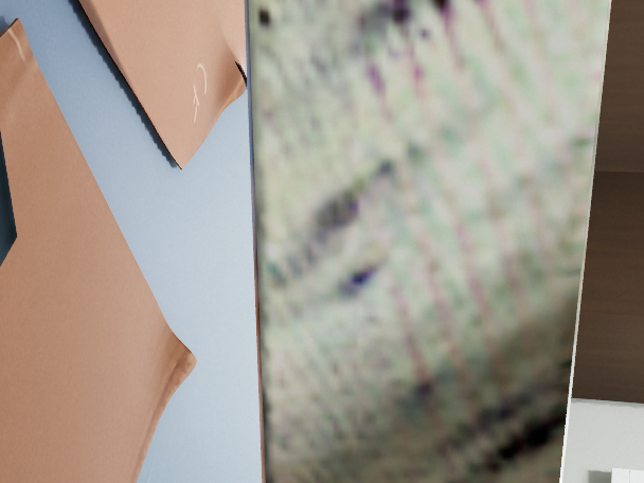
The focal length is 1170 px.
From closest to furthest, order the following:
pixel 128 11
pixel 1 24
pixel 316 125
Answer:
pixel 316 125 < pixel 1 24 < pixel 128 11

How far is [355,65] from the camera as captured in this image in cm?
6.8

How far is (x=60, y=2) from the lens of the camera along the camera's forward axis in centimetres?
41.4

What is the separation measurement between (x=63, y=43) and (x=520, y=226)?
1.205 ft

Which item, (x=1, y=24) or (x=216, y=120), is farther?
(x=216, y=120)

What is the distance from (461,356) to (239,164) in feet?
1.75

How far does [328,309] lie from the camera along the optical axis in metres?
0.07

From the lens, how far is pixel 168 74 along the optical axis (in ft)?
1.65

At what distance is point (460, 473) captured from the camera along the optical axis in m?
0.08

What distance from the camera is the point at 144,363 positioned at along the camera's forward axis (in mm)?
495

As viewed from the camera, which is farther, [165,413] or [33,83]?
[165,413]

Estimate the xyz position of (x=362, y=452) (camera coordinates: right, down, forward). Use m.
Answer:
(0.003, 0.014, 0.080)

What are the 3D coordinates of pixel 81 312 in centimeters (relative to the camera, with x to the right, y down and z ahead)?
(-9.0, 2.7, 43.6)

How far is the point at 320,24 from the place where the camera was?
0.218ft

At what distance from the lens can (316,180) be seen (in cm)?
7.1

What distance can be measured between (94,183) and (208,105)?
119 mm

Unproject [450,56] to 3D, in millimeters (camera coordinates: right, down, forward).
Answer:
(7, -11, 67)

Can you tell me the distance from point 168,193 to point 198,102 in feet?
0.16

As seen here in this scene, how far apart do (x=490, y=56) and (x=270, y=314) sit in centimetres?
2.2

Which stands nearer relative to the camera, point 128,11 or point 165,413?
point 128,11

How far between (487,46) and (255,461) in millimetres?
604

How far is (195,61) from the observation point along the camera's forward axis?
53.0 cm

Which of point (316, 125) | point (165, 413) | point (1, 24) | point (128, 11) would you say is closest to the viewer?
point (316, 125)
